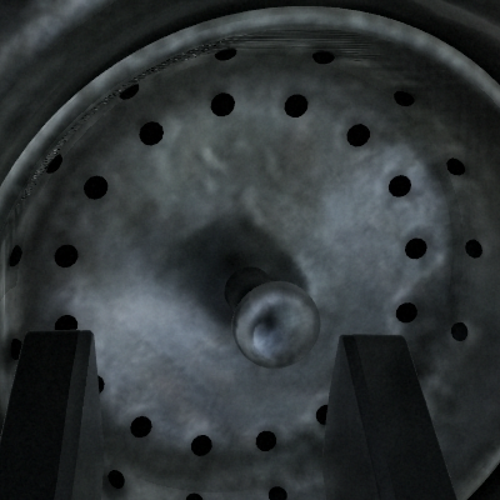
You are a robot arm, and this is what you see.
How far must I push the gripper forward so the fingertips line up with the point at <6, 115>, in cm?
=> 1.4 cm.
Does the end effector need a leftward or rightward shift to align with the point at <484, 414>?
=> Right.
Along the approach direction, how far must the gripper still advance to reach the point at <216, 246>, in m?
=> 0.032 m.
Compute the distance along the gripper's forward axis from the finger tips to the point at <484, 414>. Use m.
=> 0.019 m.
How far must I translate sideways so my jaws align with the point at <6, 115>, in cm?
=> 2.2 cm left.
